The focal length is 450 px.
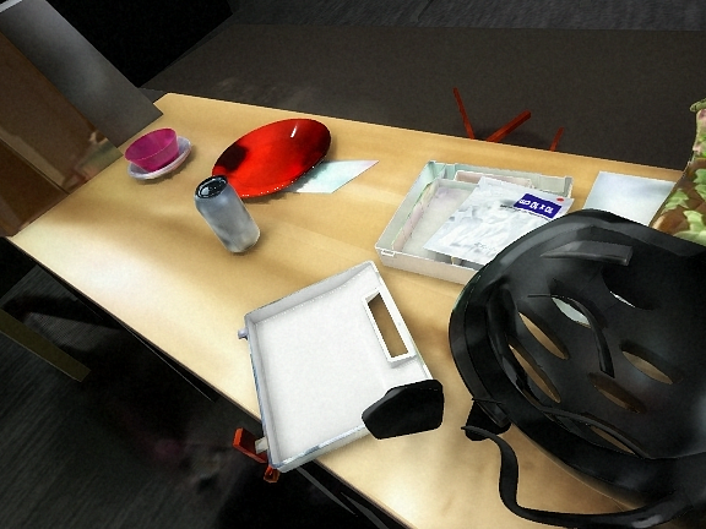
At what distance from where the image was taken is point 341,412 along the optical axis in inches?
20.77

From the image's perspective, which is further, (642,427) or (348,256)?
(348,256)

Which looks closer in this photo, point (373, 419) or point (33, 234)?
point (373, 419)

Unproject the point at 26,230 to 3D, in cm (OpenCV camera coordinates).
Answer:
(-73.2, -7.6, 104.9)

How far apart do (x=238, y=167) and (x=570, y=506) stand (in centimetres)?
83.6

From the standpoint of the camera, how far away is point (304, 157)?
3.014 ft

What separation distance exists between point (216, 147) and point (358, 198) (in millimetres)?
459

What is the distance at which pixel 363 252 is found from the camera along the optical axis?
0.695 m

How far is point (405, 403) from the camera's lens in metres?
0.403

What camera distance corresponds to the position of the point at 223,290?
0.729 meters

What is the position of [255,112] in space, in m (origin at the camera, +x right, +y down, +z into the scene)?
(-0.242, -0.382, 1.136)

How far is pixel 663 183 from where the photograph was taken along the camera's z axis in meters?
0.612

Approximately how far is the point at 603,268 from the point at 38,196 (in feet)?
3.805

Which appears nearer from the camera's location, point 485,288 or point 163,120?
point 485,288

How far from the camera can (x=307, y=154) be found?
92.2 centimetres

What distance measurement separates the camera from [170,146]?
40.19 inches

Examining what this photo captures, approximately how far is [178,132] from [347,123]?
0.483 meters
